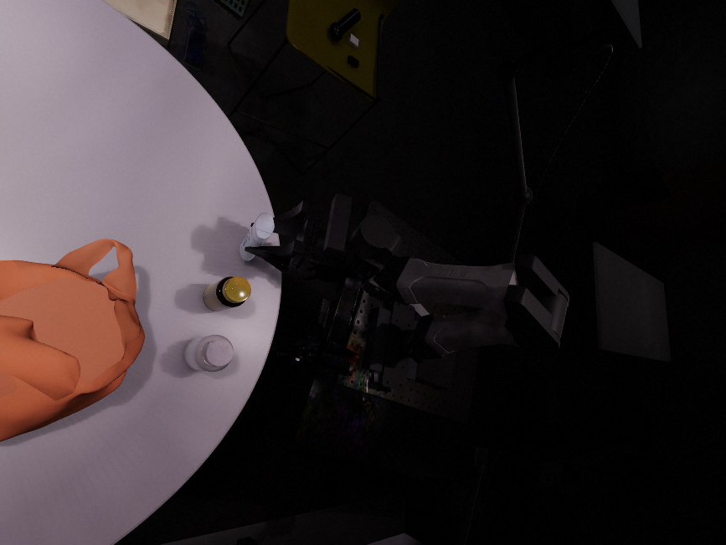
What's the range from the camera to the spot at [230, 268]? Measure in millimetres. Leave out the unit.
694
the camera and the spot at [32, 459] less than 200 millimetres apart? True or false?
false
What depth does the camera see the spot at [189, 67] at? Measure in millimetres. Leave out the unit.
1780
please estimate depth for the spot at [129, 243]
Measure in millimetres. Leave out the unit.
607
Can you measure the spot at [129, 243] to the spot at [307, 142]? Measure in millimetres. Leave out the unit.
1643
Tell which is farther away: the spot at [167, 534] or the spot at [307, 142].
spot at [307, 142]
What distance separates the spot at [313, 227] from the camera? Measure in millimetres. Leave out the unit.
592
